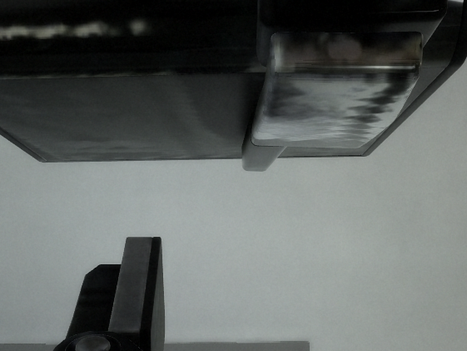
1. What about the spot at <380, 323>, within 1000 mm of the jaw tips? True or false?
True
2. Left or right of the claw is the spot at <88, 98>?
Left
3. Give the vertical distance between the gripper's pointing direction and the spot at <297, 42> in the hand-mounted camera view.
Up by 32 mm
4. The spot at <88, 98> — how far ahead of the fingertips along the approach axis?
126 mm
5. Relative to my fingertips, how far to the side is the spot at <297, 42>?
Left by 7 mm
